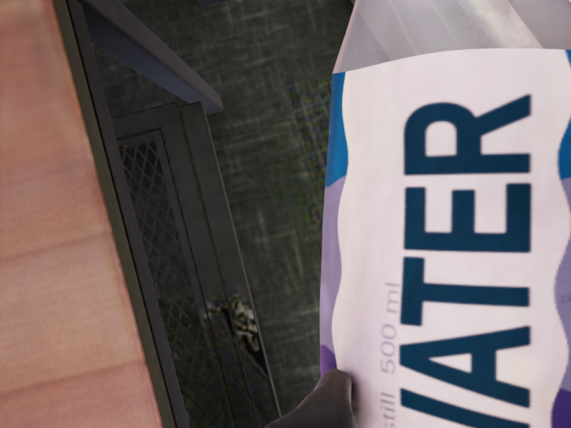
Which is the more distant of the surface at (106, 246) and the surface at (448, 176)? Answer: surface at (106, 246)
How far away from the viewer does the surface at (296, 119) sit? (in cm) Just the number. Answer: 68.2
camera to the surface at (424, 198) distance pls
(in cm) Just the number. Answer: 13.0
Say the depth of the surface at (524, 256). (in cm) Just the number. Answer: 12.3
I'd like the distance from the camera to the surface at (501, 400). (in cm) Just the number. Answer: 12.3
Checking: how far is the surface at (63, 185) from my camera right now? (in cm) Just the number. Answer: 22.2
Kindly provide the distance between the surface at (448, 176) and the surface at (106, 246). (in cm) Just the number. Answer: 13.2
